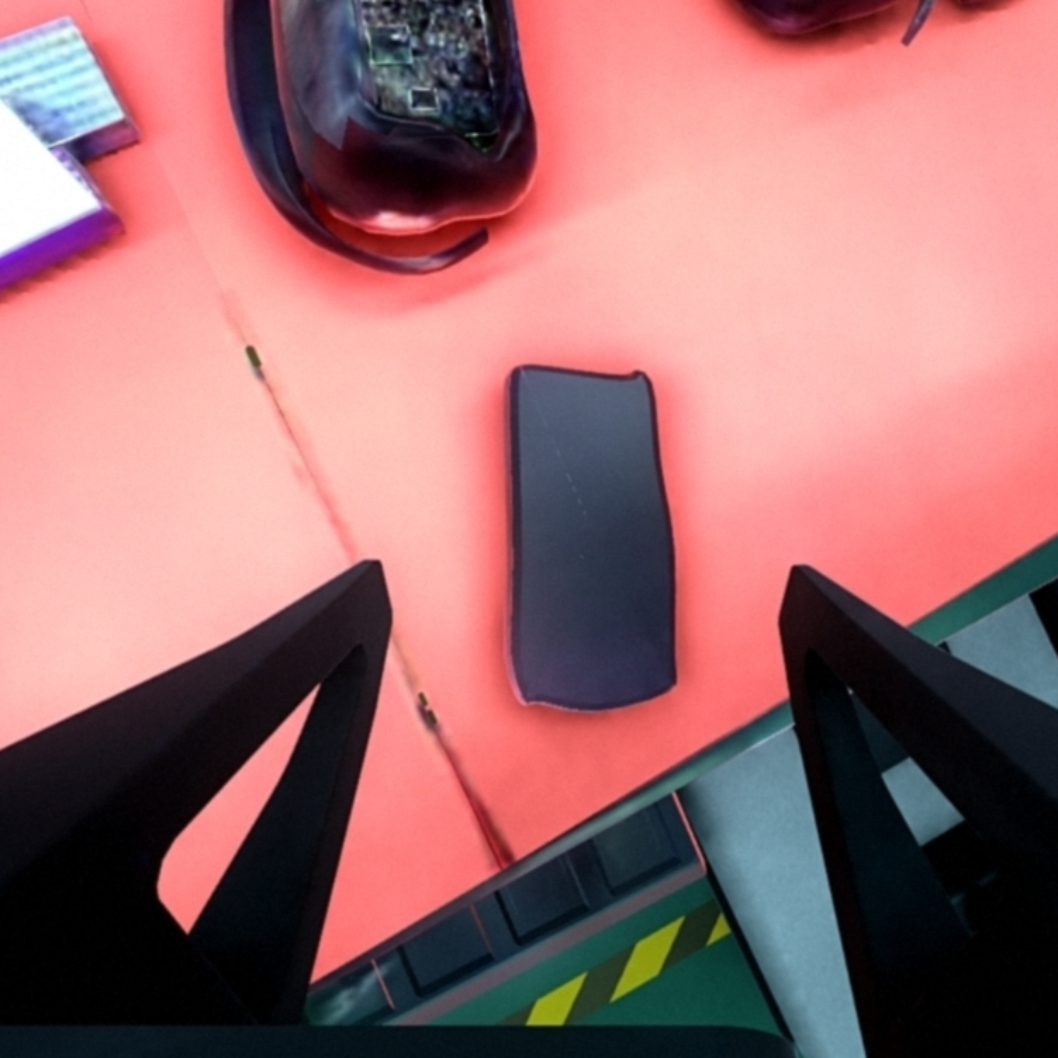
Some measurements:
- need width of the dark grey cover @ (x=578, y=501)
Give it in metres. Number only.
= 0.043
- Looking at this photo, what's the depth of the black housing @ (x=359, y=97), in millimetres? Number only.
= 131
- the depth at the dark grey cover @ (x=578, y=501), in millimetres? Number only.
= 162
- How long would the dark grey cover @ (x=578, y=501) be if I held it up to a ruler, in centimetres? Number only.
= 8.4
